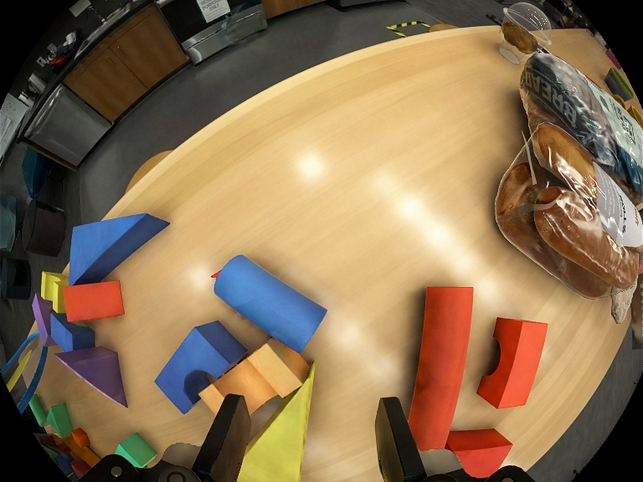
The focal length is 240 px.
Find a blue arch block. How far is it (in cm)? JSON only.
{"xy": [214, 358], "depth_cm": 14.2}
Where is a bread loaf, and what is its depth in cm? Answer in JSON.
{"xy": [556, 231], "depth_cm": 11.4}
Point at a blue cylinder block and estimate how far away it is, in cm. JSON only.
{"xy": [257, 305], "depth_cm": 14.6}
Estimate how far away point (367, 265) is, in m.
0.184
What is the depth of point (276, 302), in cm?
14.7
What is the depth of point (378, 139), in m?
0.203
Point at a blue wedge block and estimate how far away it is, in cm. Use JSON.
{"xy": [95, 264], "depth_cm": 16.7}
